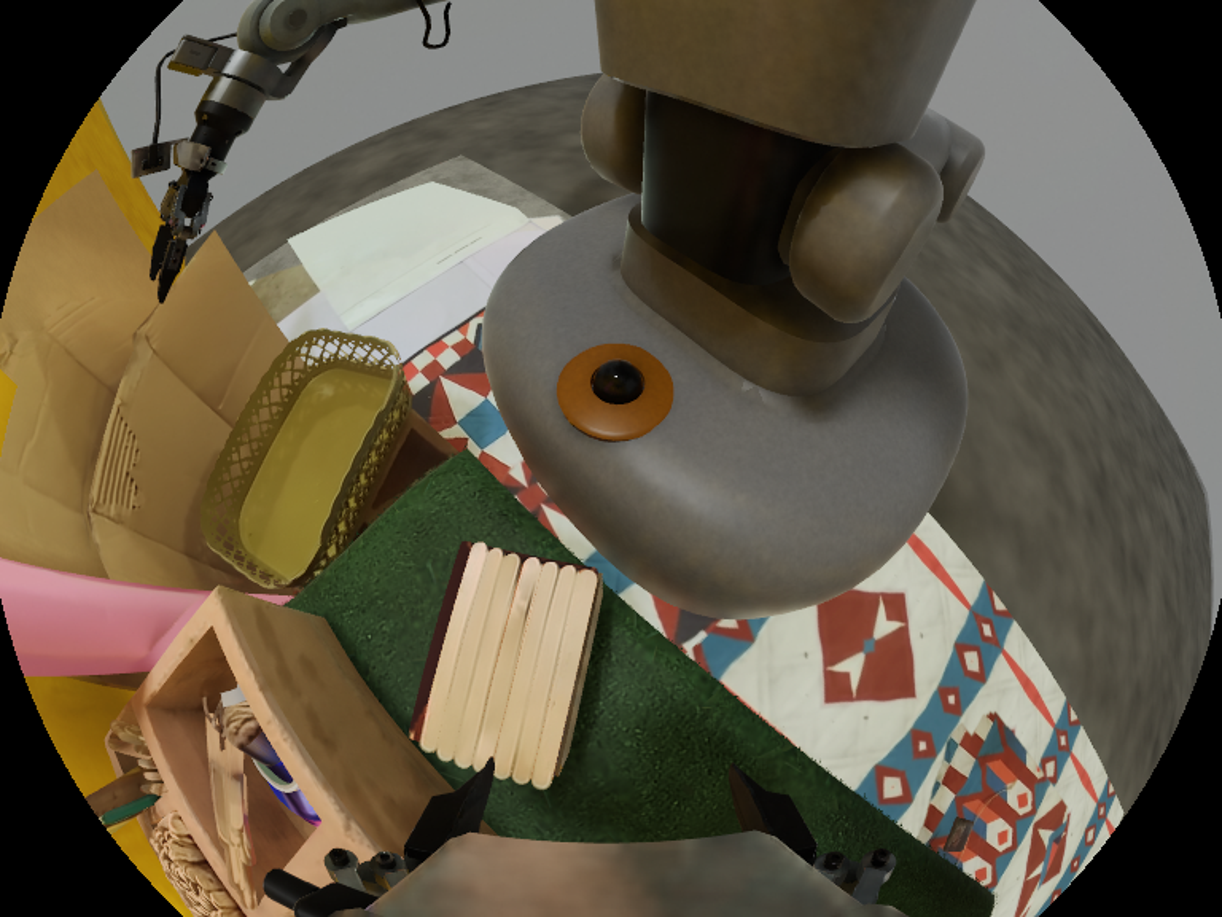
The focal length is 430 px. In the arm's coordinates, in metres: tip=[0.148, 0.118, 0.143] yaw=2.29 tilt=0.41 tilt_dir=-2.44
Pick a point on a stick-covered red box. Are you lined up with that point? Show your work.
Stick-covered red box: pixel (513, 631)
Where the gripper would land: (608, 728)
Gap right in the image ~ -0.045 m
Gap up in the image ~ 0.057 m
Image right, in the arm's axes = (cos(yaw), sin(yaw)) = (cos(2.29), sin(2.29)) = (-0.659, 0.752)
Image up, in the arm's axes = (-sin(yaw), cos(yaw)) = (-0.752, -0.659)
Move = gap right * image right + gap up * image up = -0.045 * (-0.659, 0.752) + 0.057 * (-0.752, -0.659) = (-0.013, -0.071) m
Target = tip + move = (0.148, 0.118) + (-0.013, -0.071) = (0.135, 0.047) m
Length of the move = sqrt((-0.013)**2 + (-0.071)**2) = 0.072 m
Lined up (within 0.02 m)? 0.072 >= 0.02, so no
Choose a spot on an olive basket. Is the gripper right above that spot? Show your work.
Olive basket: pixel (317, 457)
Where the gripper would land: (608, 728)
Gap right in the image ~ -0.317 m
Gap up in the image ~ 0.224 m
Image right, in the arm's axes = (cos(yaw), sin(yaw)) = (cos(2.29), sin(2.29)) = (-0.659, 0.752)
Image up, in the arm's axes = (-sin(yaw), cos(yaw)) = (-0.752, -0.659)
Move = gap right * image right + gap up * image up = -0.317 * (-0.659, 0.752) + 0.224 * (-0.752, -0.659) = (0.040, -0.386) m
Target = tip + move = (0.148, 0.118) + (0.040, -0.386) = (0.188, -0.268) m
Length of the move = sqrt(0.040**2 + (-0.386)**2) = 0.388 m
Lined up (within 0.02 m)? 0.388 >= 0.02, so no
